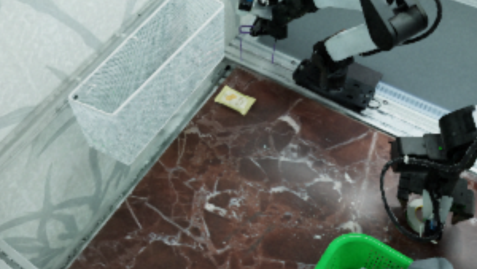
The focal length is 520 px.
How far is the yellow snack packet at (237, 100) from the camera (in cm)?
137.1
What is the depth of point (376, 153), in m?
1.202
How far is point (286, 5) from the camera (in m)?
1.260
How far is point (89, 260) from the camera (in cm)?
109.3
